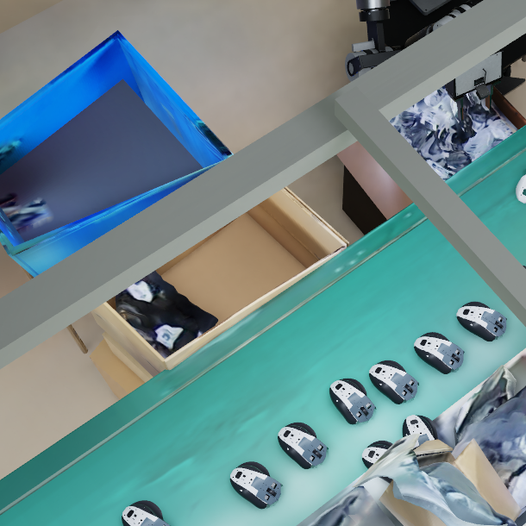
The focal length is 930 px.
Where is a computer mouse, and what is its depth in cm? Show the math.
Pixel: (390, 378)
Endpoints: (375, 363), (411, 399)
Size in the image = √((411 − 375)² + (399 − 363)²) = 51 px
Actual size ≈ 11.4 cm
Distance from the camera = focal length × actual size / size in the image = 930 × 11.4 / 51 = 207.9 cm
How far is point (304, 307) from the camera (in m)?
2.19
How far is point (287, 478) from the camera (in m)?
2.02
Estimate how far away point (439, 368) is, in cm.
211.9
